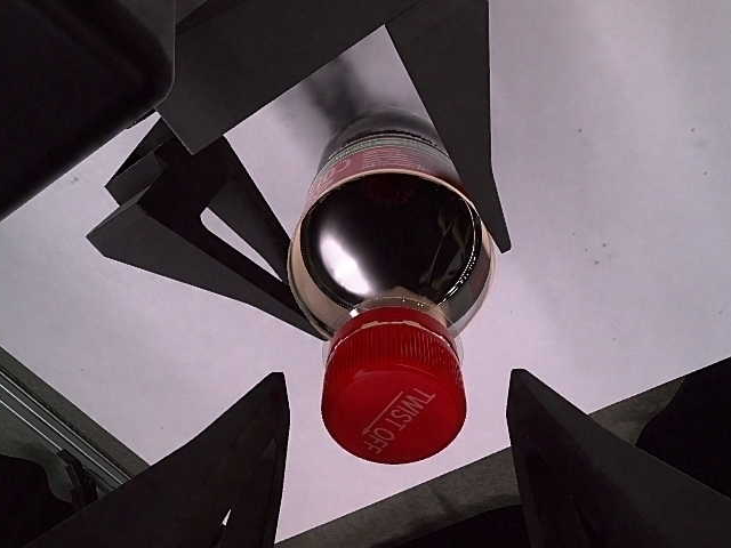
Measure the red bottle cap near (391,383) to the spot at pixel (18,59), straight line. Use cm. Approx. 7.6 cm.
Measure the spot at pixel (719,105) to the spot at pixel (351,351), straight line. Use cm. Approx. 22.0 cm.
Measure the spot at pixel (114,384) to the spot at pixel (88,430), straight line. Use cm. Approx. 117.1 cm.
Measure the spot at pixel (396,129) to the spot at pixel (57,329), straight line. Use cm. Approx. 23.2 cm.
